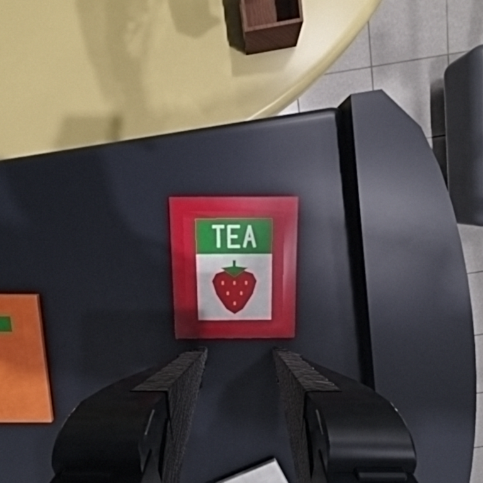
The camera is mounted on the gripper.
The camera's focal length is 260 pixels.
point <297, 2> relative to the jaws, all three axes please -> The TCP reaches point <297, 2> after a tool-frame translation of 64 mm to the right, 304 mm up and 202 mm forward.
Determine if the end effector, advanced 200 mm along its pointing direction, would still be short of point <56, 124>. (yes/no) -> Yes
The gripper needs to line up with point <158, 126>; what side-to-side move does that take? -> The lateral move that lines the hand up with point <158, 126> is 116 mm to the left.
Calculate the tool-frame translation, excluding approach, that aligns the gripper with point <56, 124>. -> The sideways and vertical offset from the gripper's axis to point <56, 124> is 257 mm to the left and 186 mm up.
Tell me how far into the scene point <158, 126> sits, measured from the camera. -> The z-distance from the camera to point <158, 126> is 368 mm.
